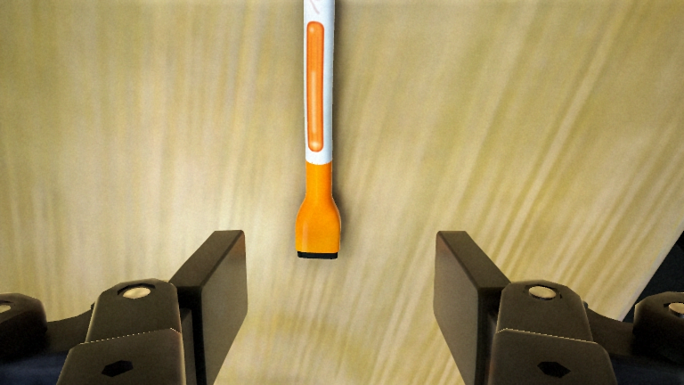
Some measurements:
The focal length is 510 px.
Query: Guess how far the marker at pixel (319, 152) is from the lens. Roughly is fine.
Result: It's roughly 19 cm from the lens.
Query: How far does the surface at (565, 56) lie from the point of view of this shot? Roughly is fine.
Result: 18 cm from the camera.
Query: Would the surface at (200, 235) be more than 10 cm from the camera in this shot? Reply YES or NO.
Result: YES
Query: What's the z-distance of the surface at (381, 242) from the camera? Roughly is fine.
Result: Roughly 23 cm.
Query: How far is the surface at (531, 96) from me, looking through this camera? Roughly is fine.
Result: It's roughly 19 cm from the lens.
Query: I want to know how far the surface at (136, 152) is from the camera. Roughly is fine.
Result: The camera is 21 cm from the surface at (136, 152).
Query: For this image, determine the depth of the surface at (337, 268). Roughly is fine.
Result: Approximately 24 cm.
